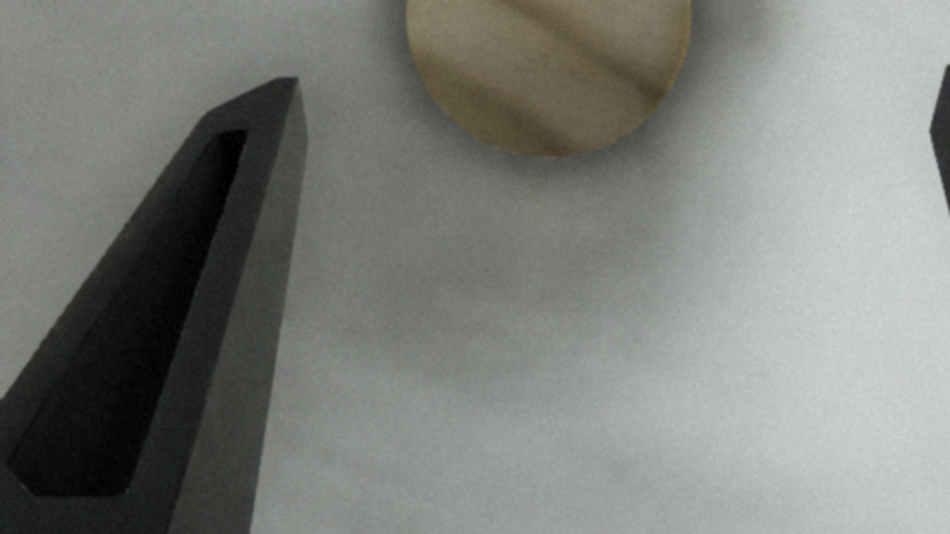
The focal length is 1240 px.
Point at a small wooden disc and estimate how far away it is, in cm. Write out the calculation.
Pixel: (532, 21)
Edges: (405, 22), (690, 22)
Apparent size = 690 - 405 = 285 px
Physical size ≈ 3.1 cm
Distance from the camera = focal length * physical size / apparent size = 1240 * 3.1 / 285 = 13.5 cm
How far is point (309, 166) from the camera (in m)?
0.161
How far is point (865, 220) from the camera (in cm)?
16.3
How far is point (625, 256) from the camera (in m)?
0.164
